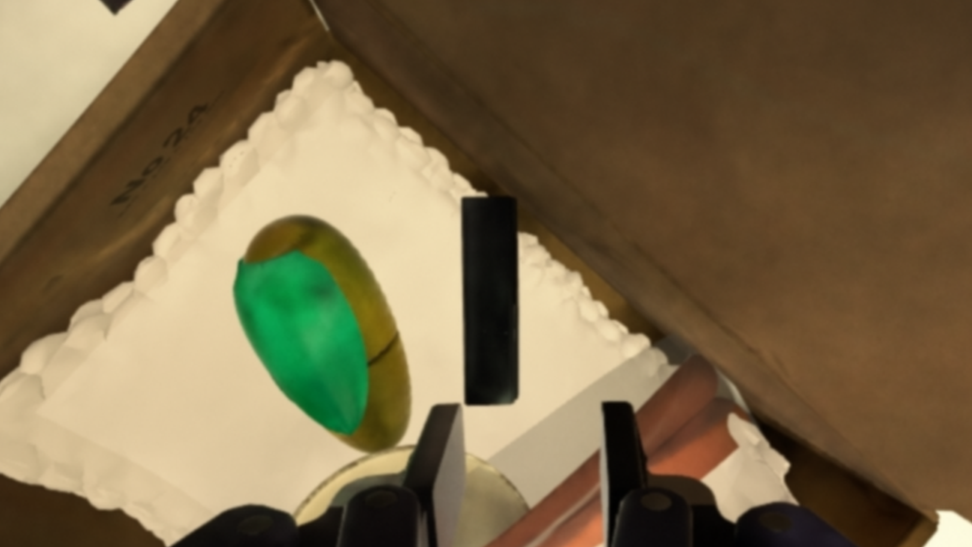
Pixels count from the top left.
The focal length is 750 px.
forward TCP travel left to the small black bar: 80 millimetres
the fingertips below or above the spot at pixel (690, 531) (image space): above
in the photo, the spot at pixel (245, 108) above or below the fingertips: above
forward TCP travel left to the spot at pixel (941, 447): 14 millimetres
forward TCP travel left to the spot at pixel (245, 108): 86 millimetres
